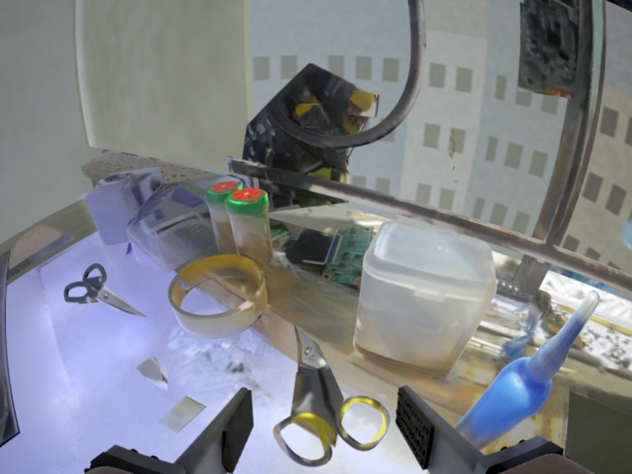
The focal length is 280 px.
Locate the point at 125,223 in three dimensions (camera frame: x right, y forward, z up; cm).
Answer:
(-24.6, 30.4, 1.8)

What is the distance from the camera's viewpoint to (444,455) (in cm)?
7.6

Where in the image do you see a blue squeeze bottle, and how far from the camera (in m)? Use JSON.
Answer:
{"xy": [525, 383], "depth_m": 0.086}

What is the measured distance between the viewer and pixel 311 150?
0.281 m

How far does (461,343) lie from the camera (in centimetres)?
14.8

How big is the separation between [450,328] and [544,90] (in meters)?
0.171

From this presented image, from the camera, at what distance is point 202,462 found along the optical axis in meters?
0.067

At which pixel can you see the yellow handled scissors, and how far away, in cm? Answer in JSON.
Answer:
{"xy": [314, 402], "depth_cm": 14.6}

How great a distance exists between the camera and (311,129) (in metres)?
0.267

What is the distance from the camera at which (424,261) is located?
0.150 metres

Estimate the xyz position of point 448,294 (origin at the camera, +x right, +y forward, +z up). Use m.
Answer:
(0.070, 0.135, -0.030)

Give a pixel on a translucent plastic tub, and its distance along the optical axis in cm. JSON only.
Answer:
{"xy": [448, 282], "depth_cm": 13.4}

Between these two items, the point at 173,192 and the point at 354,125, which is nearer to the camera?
the point at 354,125

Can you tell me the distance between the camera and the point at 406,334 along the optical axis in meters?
0.162

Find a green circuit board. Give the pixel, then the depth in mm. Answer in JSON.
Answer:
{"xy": [340, 266], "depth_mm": 257}

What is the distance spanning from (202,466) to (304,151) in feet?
0.909

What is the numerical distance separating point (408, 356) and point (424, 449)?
0.273ft

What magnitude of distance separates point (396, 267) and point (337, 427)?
0.314 ft

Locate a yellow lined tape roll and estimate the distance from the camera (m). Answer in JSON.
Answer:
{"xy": [231, 266], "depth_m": 0.263}

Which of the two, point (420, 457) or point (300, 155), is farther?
point (300, 155)

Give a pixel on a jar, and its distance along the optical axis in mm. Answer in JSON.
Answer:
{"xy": [245, 231], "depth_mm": 244}

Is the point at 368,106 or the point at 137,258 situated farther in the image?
the point at 137,258

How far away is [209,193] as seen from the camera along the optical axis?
25.6cm
